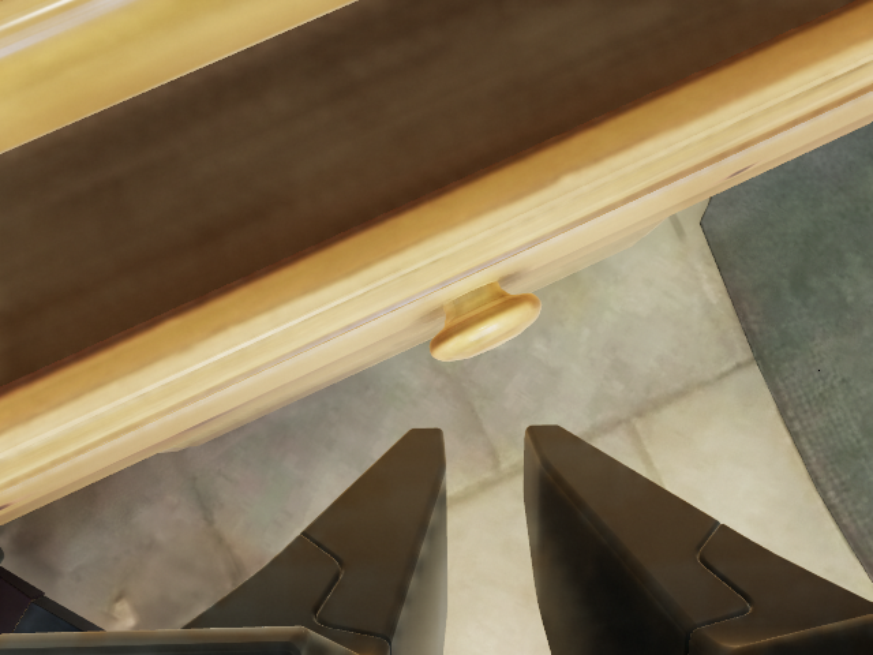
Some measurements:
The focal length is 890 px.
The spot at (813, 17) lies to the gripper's right.
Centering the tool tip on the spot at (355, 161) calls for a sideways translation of three centimetres left.
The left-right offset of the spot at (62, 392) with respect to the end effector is ten centimetres left.
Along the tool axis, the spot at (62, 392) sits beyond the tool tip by twelve centimetres.
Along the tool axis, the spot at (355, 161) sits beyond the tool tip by twenty-seven centimetres.
